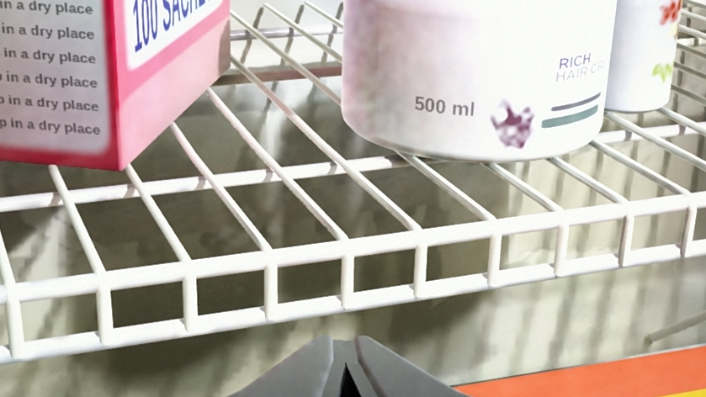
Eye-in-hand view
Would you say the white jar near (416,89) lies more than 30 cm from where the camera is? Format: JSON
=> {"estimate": true}
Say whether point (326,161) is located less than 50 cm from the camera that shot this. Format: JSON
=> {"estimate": false}
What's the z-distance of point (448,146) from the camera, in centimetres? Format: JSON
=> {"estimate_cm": 40.9}
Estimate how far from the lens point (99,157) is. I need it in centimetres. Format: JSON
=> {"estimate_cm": 39.4}
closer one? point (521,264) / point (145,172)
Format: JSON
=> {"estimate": "point (145,172)"}
